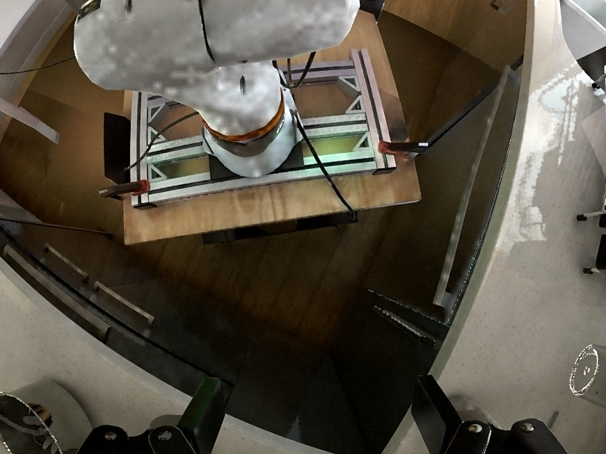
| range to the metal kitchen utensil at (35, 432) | 0.29m |
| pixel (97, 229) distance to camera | 1.30m |
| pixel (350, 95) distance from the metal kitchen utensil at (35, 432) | 0.86m |
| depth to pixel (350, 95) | 0.61m |
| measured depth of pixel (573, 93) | 0.45m |
